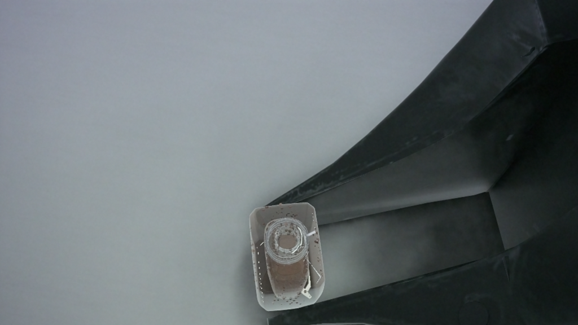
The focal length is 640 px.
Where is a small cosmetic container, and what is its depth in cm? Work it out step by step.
Pixel: (296, 250)
Endpoints: (252, 260), (321, 251)
Size in pixels = sqrt((321 - 252)^2 + (260 - 251)^2) = 70 px
Physical size: about 2.0 cm
Depth = focal length * physical size / size in pixels = 640 * 2.0 / 70 = 18.3 cm
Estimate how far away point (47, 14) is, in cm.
25.3
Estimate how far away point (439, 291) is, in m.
0.156
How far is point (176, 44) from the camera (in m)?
0.249
